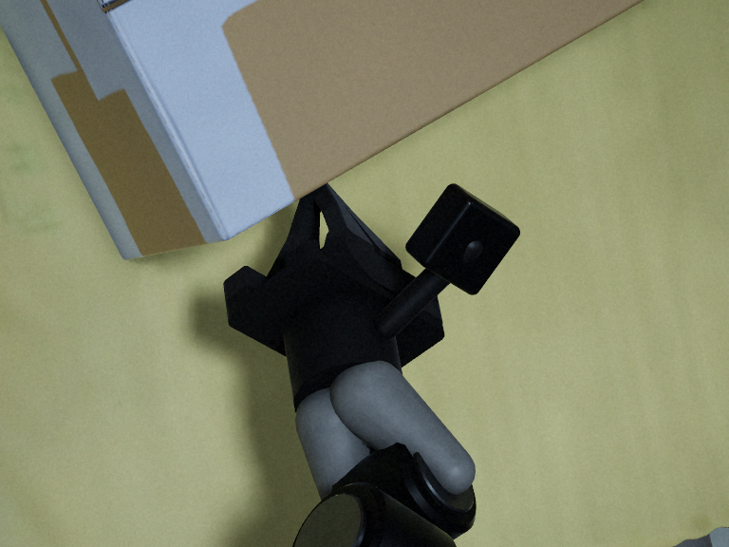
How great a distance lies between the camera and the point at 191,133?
116.7cm

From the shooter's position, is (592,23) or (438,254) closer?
(438,254)

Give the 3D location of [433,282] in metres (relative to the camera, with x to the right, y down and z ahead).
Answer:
(0.034, 0.004, 1.164)

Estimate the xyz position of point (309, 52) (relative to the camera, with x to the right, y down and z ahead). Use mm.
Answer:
(-28, -113, 1199)

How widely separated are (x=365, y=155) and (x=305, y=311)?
89mm

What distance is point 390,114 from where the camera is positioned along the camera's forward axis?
1.22 metres

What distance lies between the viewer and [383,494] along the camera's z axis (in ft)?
3.59

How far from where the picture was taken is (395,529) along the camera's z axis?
108.1 centimetres

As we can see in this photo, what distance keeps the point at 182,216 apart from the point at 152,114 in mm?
62

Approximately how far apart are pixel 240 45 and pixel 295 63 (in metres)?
0.03

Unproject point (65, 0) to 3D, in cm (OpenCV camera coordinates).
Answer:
(-15.1, -13.8, 118.7)

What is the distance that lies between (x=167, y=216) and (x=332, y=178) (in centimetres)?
9.0

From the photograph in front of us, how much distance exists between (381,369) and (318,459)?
0.06 m

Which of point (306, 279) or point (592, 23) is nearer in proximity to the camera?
point (306, 279)

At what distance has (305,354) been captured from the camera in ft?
3.84

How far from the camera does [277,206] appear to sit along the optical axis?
118.5cm

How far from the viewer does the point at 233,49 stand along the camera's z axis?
3.871 ft

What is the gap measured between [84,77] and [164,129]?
0.08m

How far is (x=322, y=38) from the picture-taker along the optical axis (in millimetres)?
1202

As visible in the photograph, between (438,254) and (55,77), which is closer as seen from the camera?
(438,254)

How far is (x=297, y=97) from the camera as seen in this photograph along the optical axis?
3.917 feet
